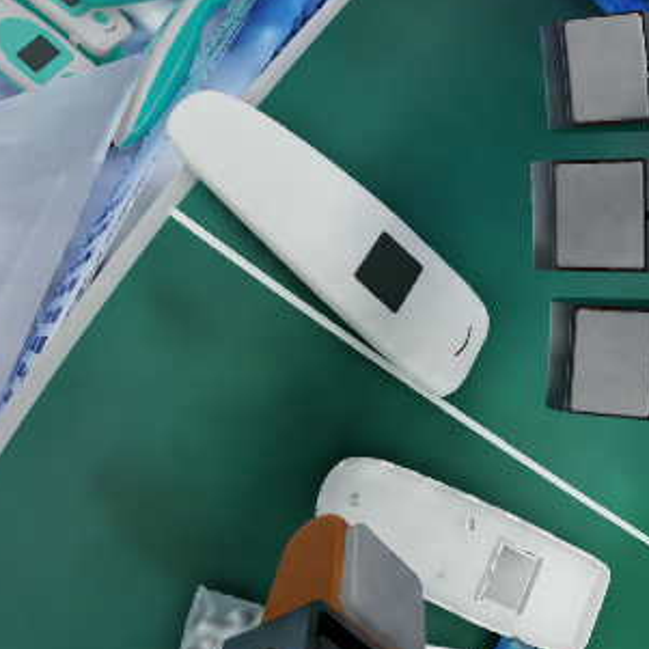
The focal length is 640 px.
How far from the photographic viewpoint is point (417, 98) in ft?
0.783

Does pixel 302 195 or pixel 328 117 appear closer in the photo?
pixel 302 195

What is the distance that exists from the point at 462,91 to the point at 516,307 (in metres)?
0.093

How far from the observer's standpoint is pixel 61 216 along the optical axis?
1.032 ft

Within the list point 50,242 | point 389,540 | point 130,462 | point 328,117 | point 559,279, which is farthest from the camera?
point 50,242

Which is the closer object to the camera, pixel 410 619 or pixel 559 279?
pixel 410 619

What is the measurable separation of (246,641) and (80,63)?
0.333 meters

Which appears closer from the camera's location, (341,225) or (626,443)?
(341,225)

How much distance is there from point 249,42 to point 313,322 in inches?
6.66

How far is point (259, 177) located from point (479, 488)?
132 mm

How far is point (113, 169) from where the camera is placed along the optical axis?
35.7 cm

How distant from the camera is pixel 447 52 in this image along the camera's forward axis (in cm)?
25.1

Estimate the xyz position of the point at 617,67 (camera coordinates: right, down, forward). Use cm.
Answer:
(7.1, -6.0, 13.3)

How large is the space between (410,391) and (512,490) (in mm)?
57

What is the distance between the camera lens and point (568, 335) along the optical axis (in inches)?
6.05

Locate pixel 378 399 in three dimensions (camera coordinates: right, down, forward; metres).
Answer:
(0.018, 0.025, 0.209)

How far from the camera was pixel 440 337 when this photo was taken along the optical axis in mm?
211

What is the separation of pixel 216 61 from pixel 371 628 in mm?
264

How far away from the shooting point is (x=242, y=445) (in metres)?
0.187

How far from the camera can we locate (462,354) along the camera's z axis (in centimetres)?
21.5

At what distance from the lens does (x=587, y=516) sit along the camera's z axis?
9.36 inches

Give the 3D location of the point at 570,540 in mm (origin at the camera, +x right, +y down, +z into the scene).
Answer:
(97, 88, 232)

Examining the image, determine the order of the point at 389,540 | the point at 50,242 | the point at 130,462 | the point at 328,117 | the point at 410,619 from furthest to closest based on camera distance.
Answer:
1. the point at 50,242
2. the point at 328,117
3. the point at 389,540
4. the point at 130,462
5. the point at 410,619
